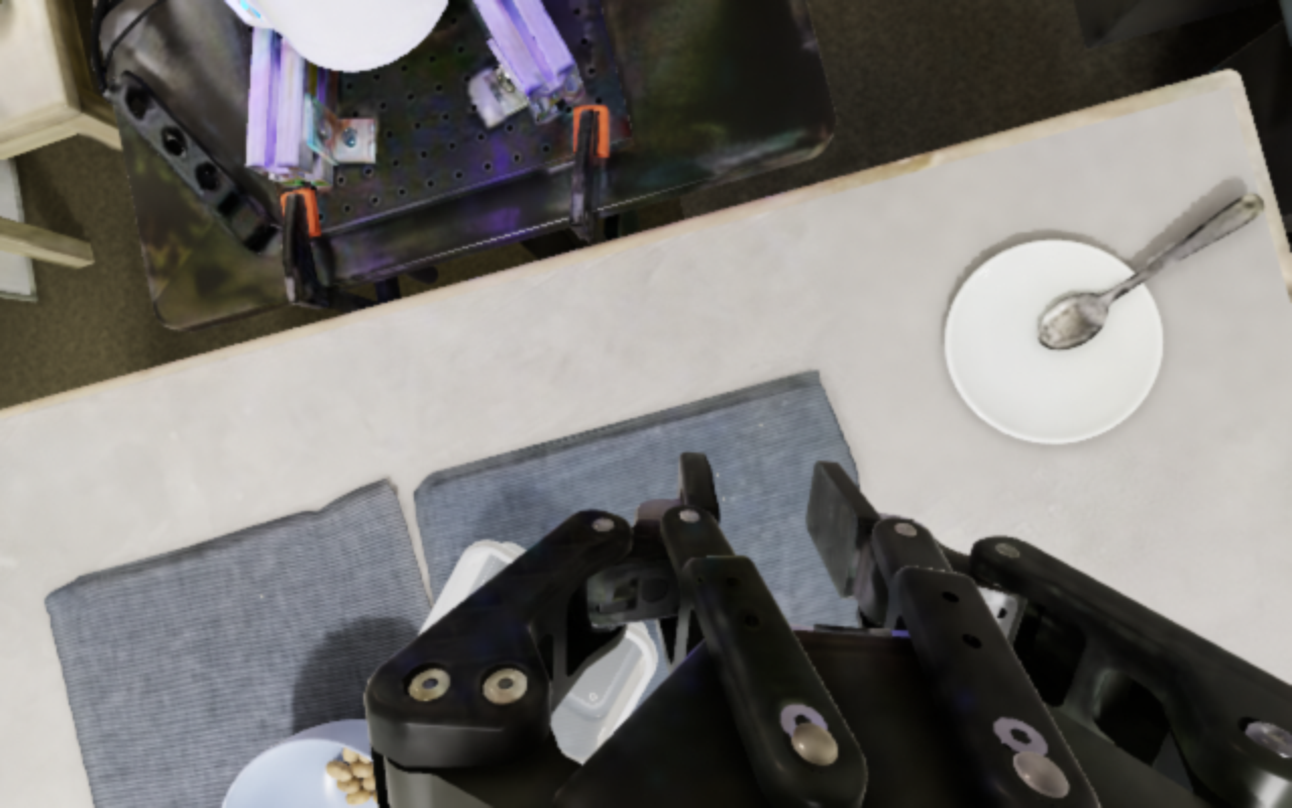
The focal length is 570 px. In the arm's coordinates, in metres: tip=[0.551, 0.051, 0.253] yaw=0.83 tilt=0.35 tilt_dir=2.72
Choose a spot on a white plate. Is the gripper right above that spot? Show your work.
White plate: pixel (1004, 390)
Going straight down, the gripper lands at: (729, 441)
Gap right in the image ≈ 0.188 m
Gap up in the image ≈ 0.050 m
Image right, in the arm's axes = (cos(yaw), sin(yaw)) = (cos(0.83), sin(0.83)) = (0.675, 0.738)
Image up, in the arm's axes = (-sin(yaw), cos(yaw)) = (-0.738, 0.675)
Move = gap right * image right + gap up * image up = 0.188 * (0.675, 0.738) + 0.050 * (-0.738, 0.675) = (0.090, 0.172) m
Target = tip + move = (0.551, 0.051) + (0.090, 0.172) = (0.641, 0.223) m
Distance to move = sqrt(0.090^2 + 0.172^2) = 0.194 m
Lined up (within 0.02 m)? 0.194 >= 0.02, so no
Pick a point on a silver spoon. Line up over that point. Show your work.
Silver spoon: pixel (1081, 328)
Going straight down, the gripper lands at: (729, 441)
Gap right in the image ≈ 0.234 m
Gap up in the image ≈ 0.095 m
Image right, in the arm's axes = (cos(yaw), sin(yaw)) = (cos(0.83), sin(0.83)) = (0.675, 0.738)
Image up, in the arm's axes = (-sin(yaw), cos(yaw)) = (-0.738, 0.675)
Move = gap right * image right + gap up * image up = 0.234 * (0.675, 0.738) + 0.095 * (-0.738, 0.675) = (0.088, 0.237) m
Target = tip + move = (0.551, 0.051) + (0.088, 0.237) = (0.639, 0.288) m
Distance to move = sqrt(0.088^2 + 0.237^2) = 0.253 m
Lined up to begin with (within 0.02 m)? 0.253 >= 0.02, so no
